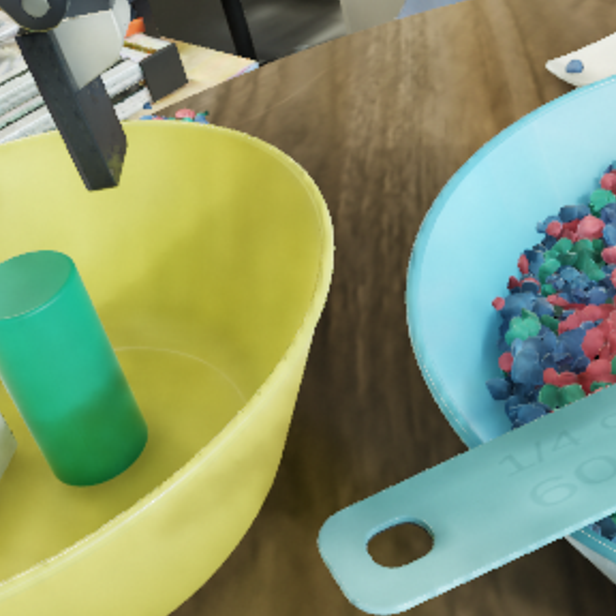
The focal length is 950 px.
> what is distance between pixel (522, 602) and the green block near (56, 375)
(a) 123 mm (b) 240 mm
a
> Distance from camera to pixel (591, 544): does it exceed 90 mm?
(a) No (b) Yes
b
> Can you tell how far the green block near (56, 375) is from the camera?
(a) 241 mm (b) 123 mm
a
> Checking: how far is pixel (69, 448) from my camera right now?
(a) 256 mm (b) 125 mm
a
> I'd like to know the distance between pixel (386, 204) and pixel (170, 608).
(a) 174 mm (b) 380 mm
a
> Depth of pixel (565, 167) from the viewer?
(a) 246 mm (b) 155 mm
a
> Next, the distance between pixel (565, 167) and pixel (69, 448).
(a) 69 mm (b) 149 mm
b
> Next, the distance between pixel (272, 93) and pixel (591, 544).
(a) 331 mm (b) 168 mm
a
